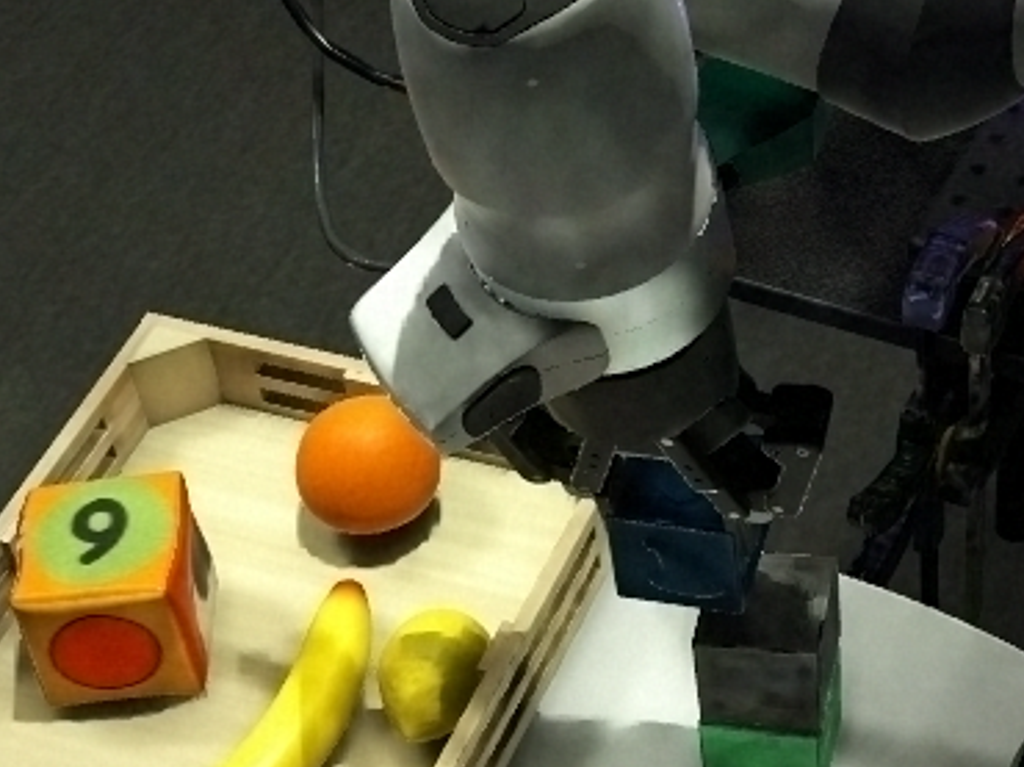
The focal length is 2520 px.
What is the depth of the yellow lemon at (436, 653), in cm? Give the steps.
Real size ≈ 6.3 cm
Edge pixels: (398, 730), (459, 609)
Size in pixels = √((459 − 398)² + (730 − 609)²) = 136 px
Distance from the camera = focal length × real size ÷ size in pixels = 2520 × 6.3 ÷ 136 = 116.7 cm
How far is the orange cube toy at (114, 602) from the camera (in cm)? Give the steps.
Real size ≈ 10.5 cm
Edge pixels: (103, 479), (123, 697)
Size in pixels = √((123 − 103)² + (697 − 479)²) = 219 px
Distance from the camera = focal length × real size ÷ size in pixels = 2520 × 10.5 ÷ 219 = 120.8 cm
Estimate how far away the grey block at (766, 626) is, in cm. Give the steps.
Real size ≈ 7.5 cm
Edge pixels: (757, 724), (774, 554)
Size in pixels = √((774 − 757)² + (724 − 554)²) = 171 px
Distance from the camera = focal length × real size ÷ size in pixels = 2520 × 7.5 ÷ 171 = 110.5 cm
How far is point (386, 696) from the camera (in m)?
1.16
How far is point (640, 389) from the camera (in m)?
0.87
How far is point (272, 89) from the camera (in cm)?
274.7
